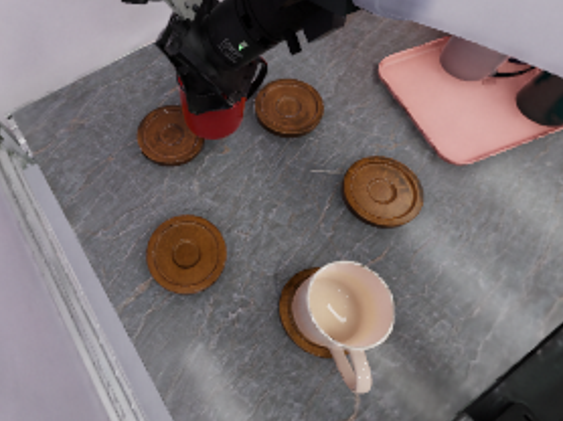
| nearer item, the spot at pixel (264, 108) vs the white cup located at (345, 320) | the white cup located at (345, 320) |
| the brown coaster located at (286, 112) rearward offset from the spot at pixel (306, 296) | 20 cm |
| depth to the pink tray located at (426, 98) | 63 cm |
